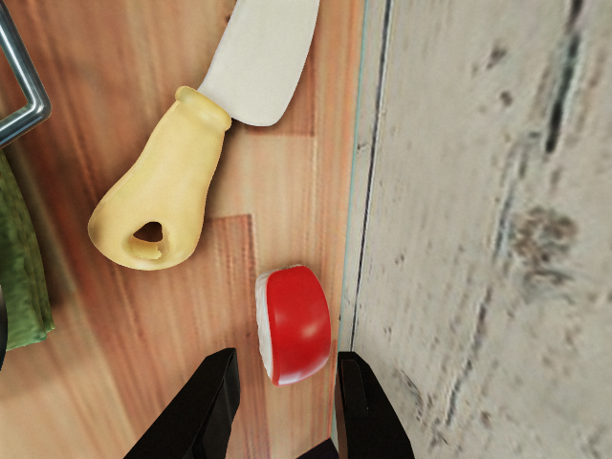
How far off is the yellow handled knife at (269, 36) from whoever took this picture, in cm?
7.2 cm.

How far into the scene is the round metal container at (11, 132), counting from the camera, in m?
0.037 m.

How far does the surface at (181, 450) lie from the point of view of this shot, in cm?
5.4 cm.

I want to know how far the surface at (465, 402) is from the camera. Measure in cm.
7.4 cm.

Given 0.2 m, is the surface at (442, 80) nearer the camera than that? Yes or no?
Yes.

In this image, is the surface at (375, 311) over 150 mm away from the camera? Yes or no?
No.

